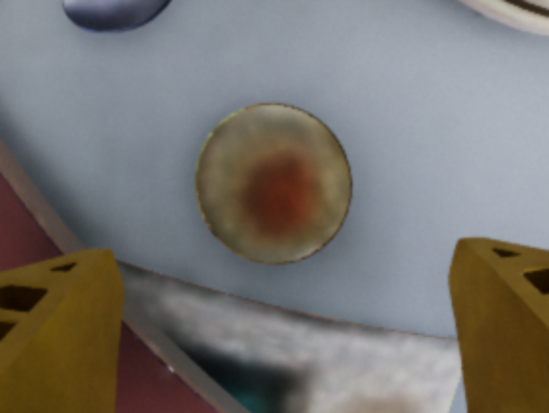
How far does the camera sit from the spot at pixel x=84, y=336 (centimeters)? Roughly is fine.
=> 8 centimeters.
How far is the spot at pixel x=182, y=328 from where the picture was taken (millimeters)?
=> 135 millimeters.
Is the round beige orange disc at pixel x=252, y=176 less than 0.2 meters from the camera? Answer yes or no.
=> Yes.
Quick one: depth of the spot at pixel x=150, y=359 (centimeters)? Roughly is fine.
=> 12 centimeters.
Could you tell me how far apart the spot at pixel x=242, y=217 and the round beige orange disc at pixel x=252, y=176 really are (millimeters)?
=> 12 millimeters.
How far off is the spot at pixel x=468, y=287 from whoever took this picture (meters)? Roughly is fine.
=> 0.09 meters.
